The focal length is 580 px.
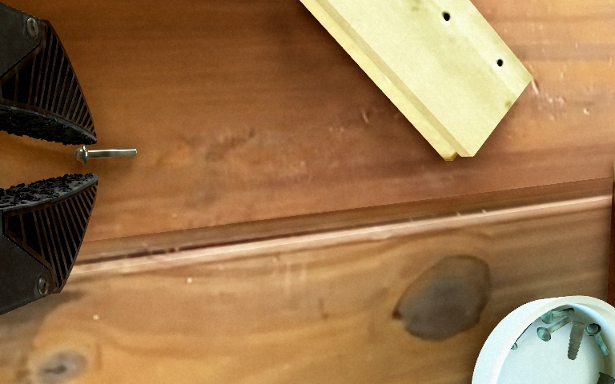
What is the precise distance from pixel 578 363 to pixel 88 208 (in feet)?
0.88

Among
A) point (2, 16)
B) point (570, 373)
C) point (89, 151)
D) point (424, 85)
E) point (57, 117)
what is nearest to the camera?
point (2, 16)

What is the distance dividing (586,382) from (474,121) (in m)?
0.17

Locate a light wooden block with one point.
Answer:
[448,50]

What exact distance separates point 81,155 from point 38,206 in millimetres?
74

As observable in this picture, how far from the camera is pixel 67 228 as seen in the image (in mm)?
164

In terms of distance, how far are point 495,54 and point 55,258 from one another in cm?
21.0

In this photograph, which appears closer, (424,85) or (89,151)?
(89,151)

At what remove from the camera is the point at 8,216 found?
13.3 cm

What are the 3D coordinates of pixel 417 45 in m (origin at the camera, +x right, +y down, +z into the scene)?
(0.049, -0.065, 0.254)

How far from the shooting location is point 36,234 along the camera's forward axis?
0.478 feet

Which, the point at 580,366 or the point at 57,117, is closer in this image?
the point at 57,117

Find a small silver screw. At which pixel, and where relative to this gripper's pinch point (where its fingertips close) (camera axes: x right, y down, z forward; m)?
(83, 154), offset (-0.005, -0.003, 0.018)

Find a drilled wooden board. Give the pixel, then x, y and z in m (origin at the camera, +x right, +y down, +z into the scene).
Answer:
[397, 95], at (0.041, -0.044, 0.262)

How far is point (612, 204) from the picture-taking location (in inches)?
12.57

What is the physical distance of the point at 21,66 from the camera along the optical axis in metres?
0.14

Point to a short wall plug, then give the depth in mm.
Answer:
(573,346), 305 mm

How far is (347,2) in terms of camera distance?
0.792 feet

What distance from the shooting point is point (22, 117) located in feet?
0.49

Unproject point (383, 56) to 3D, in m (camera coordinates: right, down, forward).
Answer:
(0.033, -0.059, 0.249)

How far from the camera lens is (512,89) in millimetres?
273
